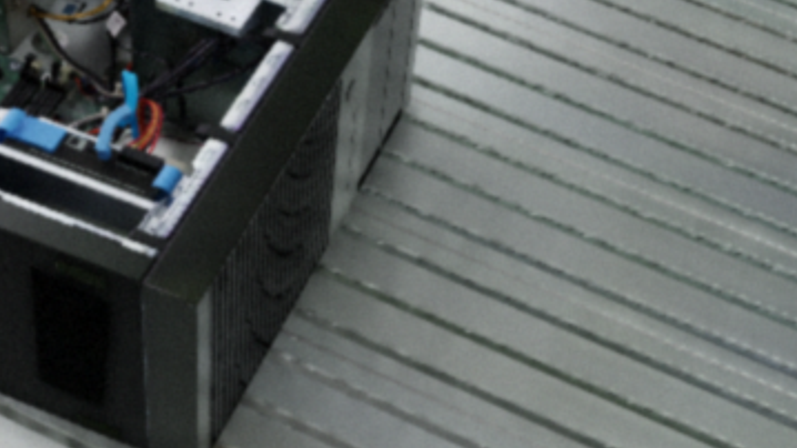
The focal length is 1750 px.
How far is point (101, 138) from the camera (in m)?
1.038
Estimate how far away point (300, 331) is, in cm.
117.3
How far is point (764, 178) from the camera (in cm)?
132.1
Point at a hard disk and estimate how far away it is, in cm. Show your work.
Position in the image: (72, 151)
Edge pixels: (0, 124), (175, 189)
Span in the image = √((175 - 0)² + (189 - 124)²) = 187 px
True span ≈ 11.5 cm
Depth = focal length · true span / span in the image = 1750 · 11.5 / 187 = 107.6 cm
